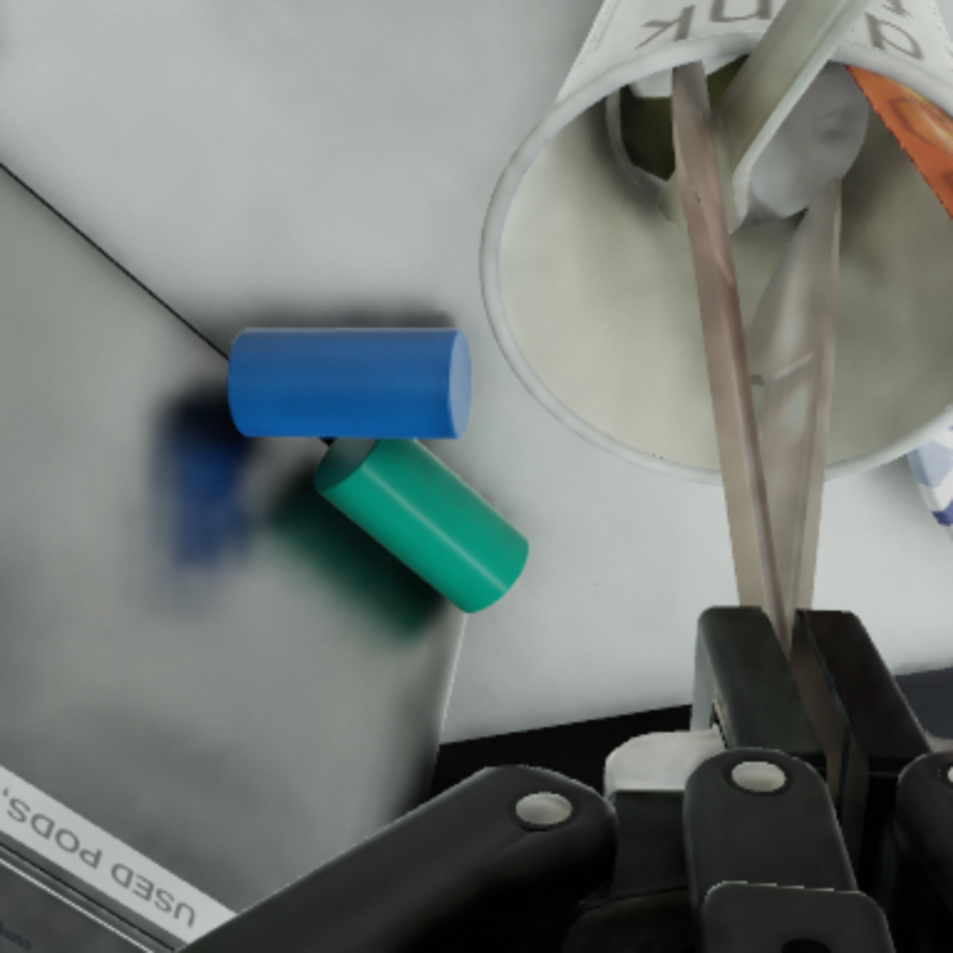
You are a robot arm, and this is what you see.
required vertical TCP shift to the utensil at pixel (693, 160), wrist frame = up: 5.3cm
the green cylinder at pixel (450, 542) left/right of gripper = left
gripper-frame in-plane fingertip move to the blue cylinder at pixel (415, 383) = left: 5.3cm / down: 1.9cm
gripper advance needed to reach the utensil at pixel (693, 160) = 6.7cm
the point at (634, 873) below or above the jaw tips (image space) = below
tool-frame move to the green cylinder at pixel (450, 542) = left: 4.6cm / down: 7.1cm / forward: 24.0cm
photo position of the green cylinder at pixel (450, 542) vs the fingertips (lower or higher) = higher
